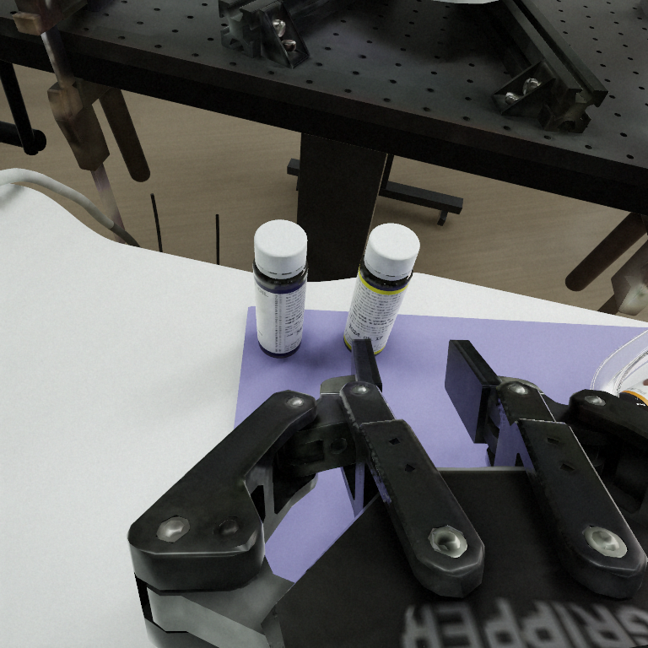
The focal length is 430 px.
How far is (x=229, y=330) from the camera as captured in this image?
0.788 ft

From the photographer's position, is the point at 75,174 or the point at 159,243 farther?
the point at 75,174

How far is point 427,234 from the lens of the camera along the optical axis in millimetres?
1382

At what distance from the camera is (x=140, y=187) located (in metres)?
1.384

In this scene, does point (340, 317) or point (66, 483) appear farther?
point (340, 317)

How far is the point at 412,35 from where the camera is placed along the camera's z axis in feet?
1.290

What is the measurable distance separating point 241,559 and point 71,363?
187mm

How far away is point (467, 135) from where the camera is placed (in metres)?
0.318

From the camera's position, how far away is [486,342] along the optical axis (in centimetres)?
24.9

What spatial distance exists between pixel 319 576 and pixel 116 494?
149 mm

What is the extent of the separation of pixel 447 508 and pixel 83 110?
43.3 cm

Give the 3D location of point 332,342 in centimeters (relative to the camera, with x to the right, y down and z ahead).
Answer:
(0.5, 1.0, 24.0)

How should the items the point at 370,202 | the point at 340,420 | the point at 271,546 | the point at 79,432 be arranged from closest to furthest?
the point at 340,420
the point at 271,546
the point at 79,432
the point at 370,202

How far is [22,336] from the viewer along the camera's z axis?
0.744ft

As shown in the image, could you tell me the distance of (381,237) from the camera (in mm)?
179

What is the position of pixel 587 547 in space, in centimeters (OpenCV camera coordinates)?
(4.2, 3.5, 6.9)

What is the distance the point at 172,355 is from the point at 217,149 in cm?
147.8
